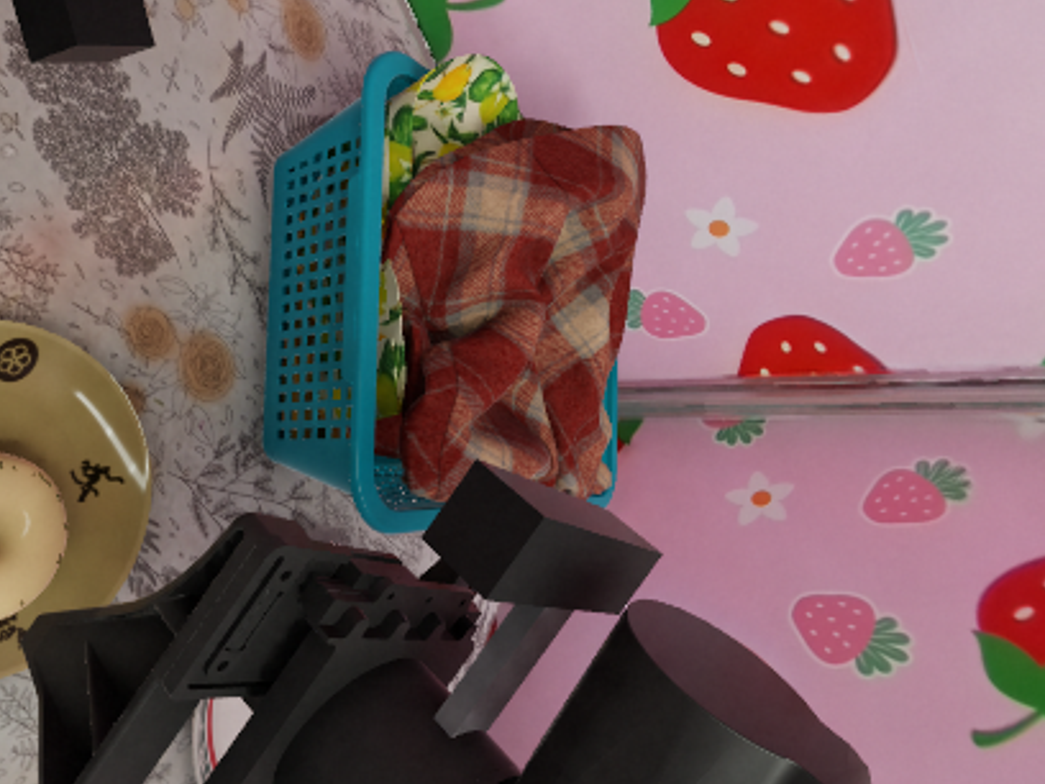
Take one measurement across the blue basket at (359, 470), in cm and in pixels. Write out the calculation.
Actual size: about 21.9 cm
Opposite edges: (340, 112), (354, 504)
Size in pixels = sqrt((354 - 340)^2 + (504 - 112)^2) = 392 px
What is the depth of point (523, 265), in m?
0.489
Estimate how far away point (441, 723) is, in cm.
24.2
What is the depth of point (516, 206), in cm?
47.4
